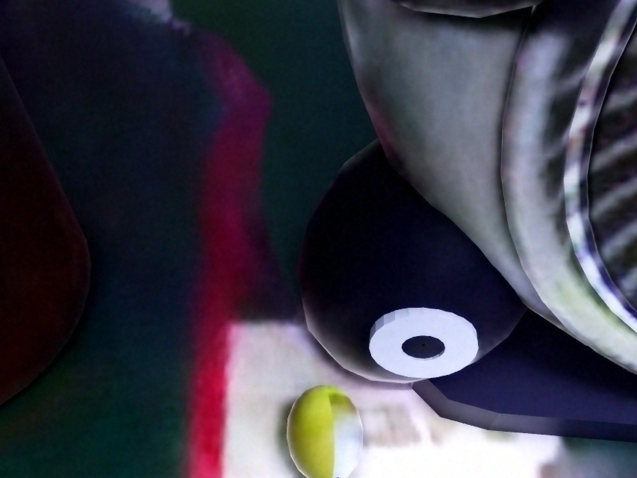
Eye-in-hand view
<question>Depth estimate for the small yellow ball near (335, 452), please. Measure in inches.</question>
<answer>6.3</answer>
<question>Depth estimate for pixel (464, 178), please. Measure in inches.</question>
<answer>4.9</answer>
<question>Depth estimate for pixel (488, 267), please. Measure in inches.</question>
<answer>5.6</answer>
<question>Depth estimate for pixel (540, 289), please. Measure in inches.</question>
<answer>5.4</answer>
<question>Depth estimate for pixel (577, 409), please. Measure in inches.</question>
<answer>6.8</answer>
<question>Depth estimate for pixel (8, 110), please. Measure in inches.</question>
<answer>5.7</answer>
